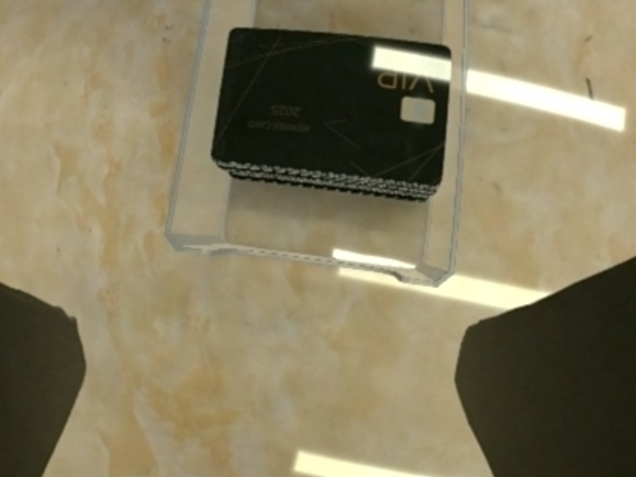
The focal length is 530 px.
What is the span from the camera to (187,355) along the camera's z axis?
23.5 centimetres

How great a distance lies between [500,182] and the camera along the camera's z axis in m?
0.226

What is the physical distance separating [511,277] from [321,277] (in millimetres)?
84

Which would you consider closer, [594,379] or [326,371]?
[594,379]

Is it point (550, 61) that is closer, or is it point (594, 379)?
point (594, 379)

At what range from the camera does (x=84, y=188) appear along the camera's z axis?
0.241 m

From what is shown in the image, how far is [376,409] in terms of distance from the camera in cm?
22.8

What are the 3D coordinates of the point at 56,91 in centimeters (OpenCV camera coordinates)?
(-13.3, -7.7, 24.3)

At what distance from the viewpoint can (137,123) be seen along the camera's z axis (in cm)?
23.9

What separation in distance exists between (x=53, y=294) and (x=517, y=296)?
0.723 ft

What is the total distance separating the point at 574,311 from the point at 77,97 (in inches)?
9.91

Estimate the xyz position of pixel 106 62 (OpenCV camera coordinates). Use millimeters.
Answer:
(-104, -89, 241)

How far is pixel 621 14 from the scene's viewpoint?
0.222m

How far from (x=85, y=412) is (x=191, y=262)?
9.7 centimetres

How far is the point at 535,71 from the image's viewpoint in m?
0.225

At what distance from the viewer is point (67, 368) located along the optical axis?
0.076 meters

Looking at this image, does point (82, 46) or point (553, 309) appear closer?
point (553, 309)

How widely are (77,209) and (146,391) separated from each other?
0.311 feet

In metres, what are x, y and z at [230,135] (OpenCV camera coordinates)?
(-0.032, -0.038, 0.193)

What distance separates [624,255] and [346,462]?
16.0 cm

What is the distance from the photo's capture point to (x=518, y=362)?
0.226 ft
